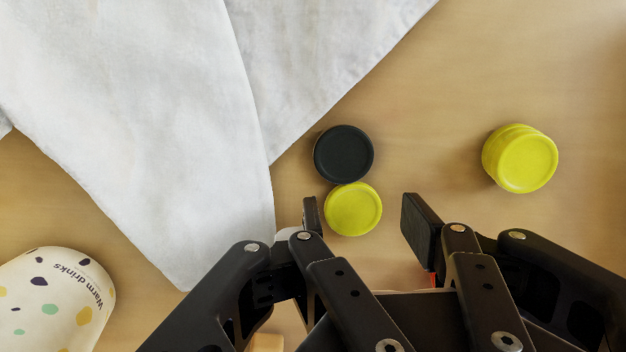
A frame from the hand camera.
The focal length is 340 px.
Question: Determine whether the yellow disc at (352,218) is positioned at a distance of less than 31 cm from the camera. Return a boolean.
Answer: true

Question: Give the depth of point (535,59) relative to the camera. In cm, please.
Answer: 17.1 cm

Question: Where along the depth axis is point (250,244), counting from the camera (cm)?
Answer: 11.7 cm

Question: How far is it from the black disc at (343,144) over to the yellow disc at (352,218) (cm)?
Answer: 4.3 cm

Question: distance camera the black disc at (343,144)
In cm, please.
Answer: 17.5 cm

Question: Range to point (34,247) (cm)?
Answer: 19.1 cm

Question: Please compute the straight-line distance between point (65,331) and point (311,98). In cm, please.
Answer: 15.3 cm

